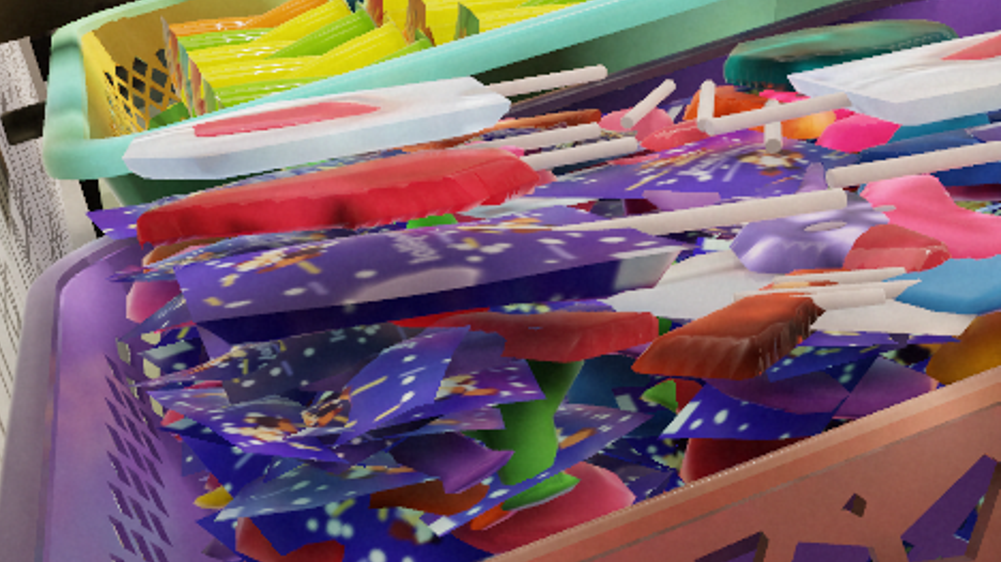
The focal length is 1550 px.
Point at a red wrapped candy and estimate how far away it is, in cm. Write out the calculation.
Position in the image: (452, 186)
Edge pixels: (137, 232), (530, 166)
Apparent span = √((530 − 137)² + (232 − 166)²) = 399 px
Physical span ≈ 6.9 cm
Distance = focal length × physical span ÷ apparent span = 1550 × 6.9 ÷ 399 = 26.8 cm
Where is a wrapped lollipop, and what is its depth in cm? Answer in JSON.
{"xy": [475, 251], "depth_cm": 20.6}
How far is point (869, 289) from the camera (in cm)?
21.3
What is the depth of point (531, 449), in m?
0.203
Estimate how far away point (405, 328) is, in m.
0.221
